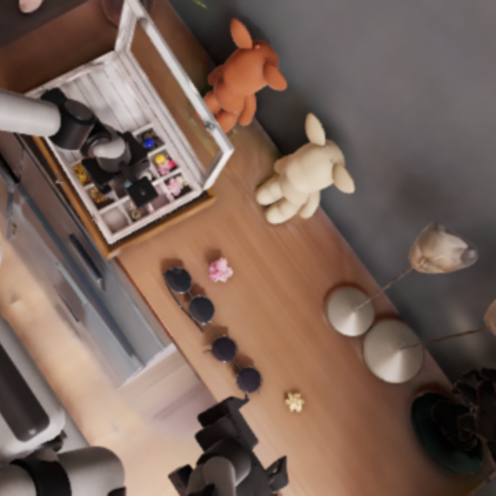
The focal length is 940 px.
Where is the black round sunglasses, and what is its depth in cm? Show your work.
Pixel: (251, 376)
Edges: (214, 341), (258, 388)
Apparent size = sqrt((258 - 214)**2 + (388 - 341)**2) = 64 px
Actual size ~ 11.6 cm
Depth = focal length * actual size / apparent size = 940 * 11.6 / 64 = 170.4 cm
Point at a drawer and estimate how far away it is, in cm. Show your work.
Pixel: (120, 349)
Edges: (13, 196), (134, 374)
Apparent size = sqrt((134 - 13)**2 + (374 - 196)**2) = 215 px
Actual size ~ 47.7 cm
Depth = focal length * actual size / apparent size = 940 * 47.7 / 215 = 208.5 cm
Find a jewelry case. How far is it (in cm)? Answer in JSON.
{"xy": [155, 79], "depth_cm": 172.2}
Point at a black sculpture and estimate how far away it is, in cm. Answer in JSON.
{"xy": [431, 415], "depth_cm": 174.3}
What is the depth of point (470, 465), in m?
1.728
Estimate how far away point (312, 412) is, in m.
1.732
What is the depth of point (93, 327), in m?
2.128
